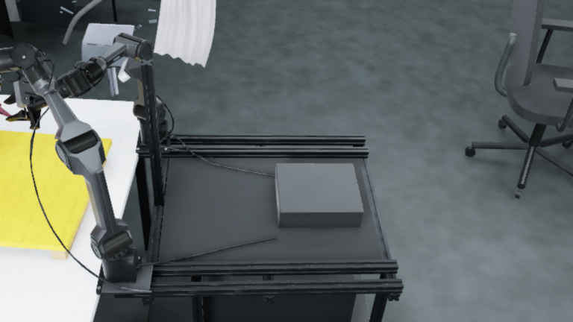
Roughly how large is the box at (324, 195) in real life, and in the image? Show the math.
True span ≈ 26.7 cm
Endpoints: (276, 195), (360, 195)
Span in pixels = 360 - 276 = 84 px
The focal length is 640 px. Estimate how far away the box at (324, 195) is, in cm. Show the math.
Depth = focal length × true span / span in pixels = 640 × 26.7 / 84 = 203.4 cm
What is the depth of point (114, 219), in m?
1.645
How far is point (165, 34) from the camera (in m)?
3.215
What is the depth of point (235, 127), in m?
3.567
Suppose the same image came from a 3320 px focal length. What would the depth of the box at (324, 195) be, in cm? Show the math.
Depth = focal length × true span / span in pixels = 3320 × 26.7 / 84 = 1055.3 cm
